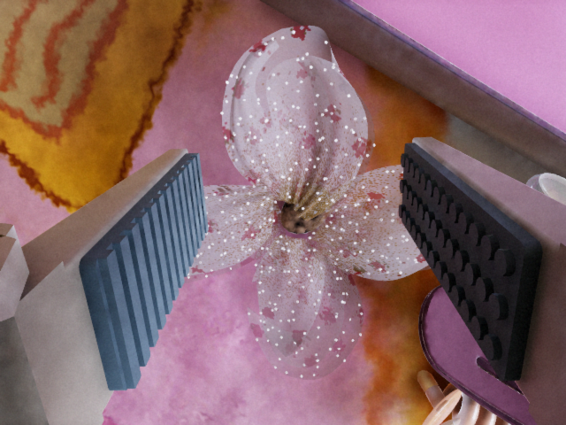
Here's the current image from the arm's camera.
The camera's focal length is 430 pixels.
Camera frame vertical offset sign from the tool axis for the point at (x=149, y=16)	Up
L/R offset from the gripper to the grey box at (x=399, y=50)	Right 3 centimetres
hand lateral shift for the point at (x=450, y=59)	Right 5 centimetres
